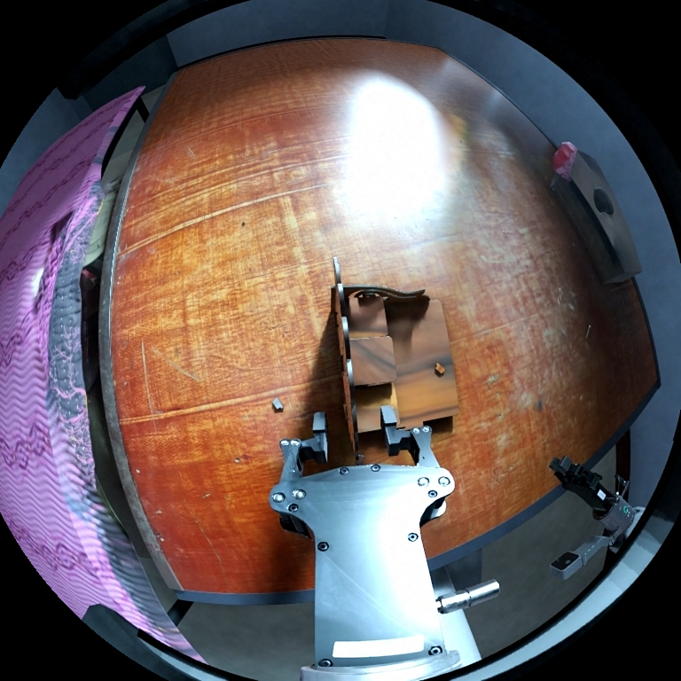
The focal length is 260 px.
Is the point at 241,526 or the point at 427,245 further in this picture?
the point at 427,245

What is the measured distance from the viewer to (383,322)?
343 mm

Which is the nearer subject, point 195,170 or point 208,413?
point 208,413

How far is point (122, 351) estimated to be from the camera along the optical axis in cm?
36.9

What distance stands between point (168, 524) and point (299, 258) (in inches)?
20.69

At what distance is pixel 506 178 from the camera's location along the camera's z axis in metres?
0.498

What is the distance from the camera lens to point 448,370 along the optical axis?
0.376 metres

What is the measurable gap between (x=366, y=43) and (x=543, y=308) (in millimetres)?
1504

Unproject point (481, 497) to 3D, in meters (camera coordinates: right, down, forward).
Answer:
(0.238, 0.265, 0.346)

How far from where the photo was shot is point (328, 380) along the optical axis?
37.8 centimetres

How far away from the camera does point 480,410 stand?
377mm

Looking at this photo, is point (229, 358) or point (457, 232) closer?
point (229, 358)

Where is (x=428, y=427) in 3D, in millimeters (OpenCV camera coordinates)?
(54, 54, 150)

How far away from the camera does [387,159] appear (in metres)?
0.479

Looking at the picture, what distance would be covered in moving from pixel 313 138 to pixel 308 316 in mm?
444

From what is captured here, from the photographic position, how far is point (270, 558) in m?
0.312

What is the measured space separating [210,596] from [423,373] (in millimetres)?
574

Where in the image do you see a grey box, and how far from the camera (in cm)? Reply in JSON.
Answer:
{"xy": [599, 239], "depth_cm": 41.4}
